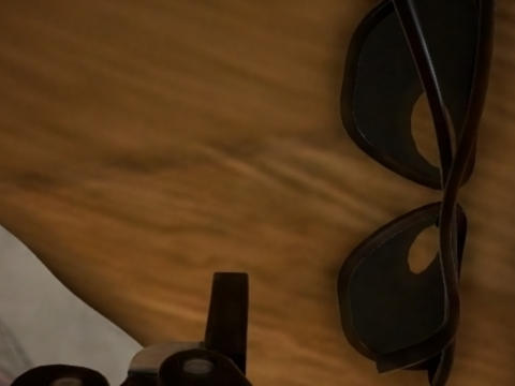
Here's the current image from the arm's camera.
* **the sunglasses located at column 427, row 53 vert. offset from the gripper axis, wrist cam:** up: 1.9 in
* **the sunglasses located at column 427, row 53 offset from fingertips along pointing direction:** 1.7 in
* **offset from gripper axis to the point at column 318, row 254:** left: 0.3 in, then down: 0.7 in
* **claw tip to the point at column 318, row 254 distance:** 3.2 in
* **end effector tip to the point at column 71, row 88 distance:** 4.3 in
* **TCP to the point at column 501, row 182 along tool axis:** 2.8 in
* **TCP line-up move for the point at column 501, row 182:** right: 1.8 in, then up: 0.3 in
